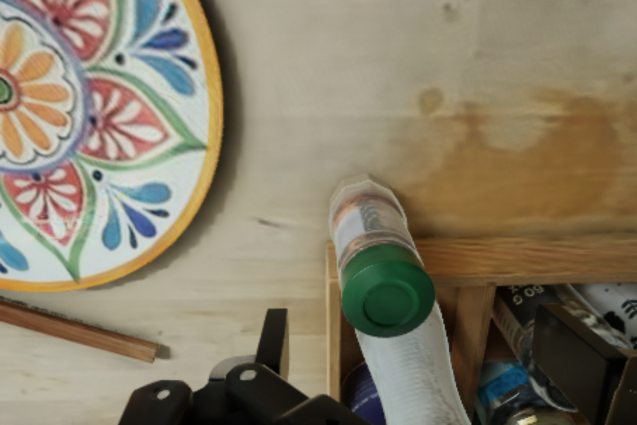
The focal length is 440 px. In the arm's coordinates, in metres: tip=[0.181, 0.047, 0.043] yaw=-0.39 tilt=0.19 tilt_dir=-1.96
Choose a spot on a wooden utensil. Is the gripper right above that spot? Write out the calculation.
Wooden utensil: pixel (148, 351)
Where the gripper would land: (393, 284)
Error right in the image: about -0.159 m
Error up in the image: about -0.124 m
Image right, in the arm's axes = (cos(yaw), sin(yaw)) = (cos(-0.39), sin(-0.39)) = (0.925, -0.380)
Image up, in the arm's axes = (-sin(yaw), cos(yaw)) = (0.380, 0.925)
Move = error right * image right + error up * image up = -0.159 * (0.925, -0.380) + (-0.124) * (0.380, 0.925) = (-0.194, -0.054) m
New position = tip + move = (0.181, 0.047) + (-0.194, -0.054) = (-0.013, -0.007) m
Distance to move = sqrt((-0.194)^2 + (-0.054)^2) = 0.201 m
Lined up (within 0.02 m)? 0.201 >= 0.02, so no
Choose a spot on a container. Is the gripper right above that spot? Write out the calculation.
Container: pixel (375, 215)
Where the gripper would land: (393, 284)
Error right in the image: about -0.002 m
Error up in the image: about 0.010 m
Image right, in the arm's axes = (cos(yaw), sin(yaw)) = (cos(-0.39), sin(-0.39)) = (0.925, -0.380)
Image up, in the arm's axes = (-sin(yaw), cos(yaw)) = (0.380, 0.925)
Move = error right * image right + error up * image up = -0.002 * (0.925, -0.380) + 0.010 * (0.380, 0.925) = (0.002, 0.010) m
New position = tip + move = (0.181, 0.047) + (0.002, 0.010) = (0.183, 0.057) m
Distance to move = sqrt(0.002^2 + 0.010^2) = 0.010 m
Lined up (within 0.02 m)? 0.010 < 0.02, so yes
